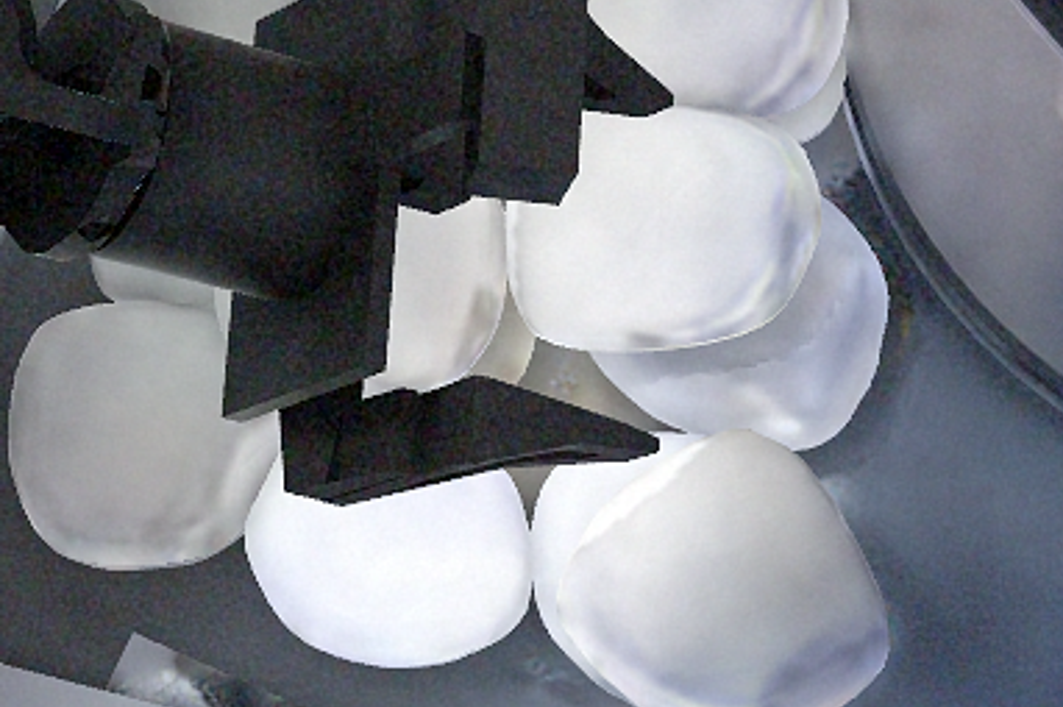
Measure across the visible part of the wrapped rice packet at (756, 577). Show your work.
Physical size ≈ 8.9 cm
Edge pixels: (615, 684), (841, 515)
Apparent size = sqrt((841 - 615)^2 + (684 - 515)^2) = 282 px
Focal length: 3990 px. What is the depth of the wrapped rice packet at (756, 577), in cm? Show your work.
Depth = focal length * physical size / apparent size = 3990 * 8.9 / 282 = 125.9 cm
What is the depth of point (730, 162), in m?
1.27
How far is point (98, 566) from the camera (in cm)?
129.5
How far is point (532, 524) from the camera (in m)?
1.29
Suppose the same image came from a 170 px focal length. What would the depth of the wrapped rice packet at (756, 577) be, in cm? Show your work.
Depth = focal length * physical size / apparent size = 170 * 8.9 / 282 = 5.4 cm
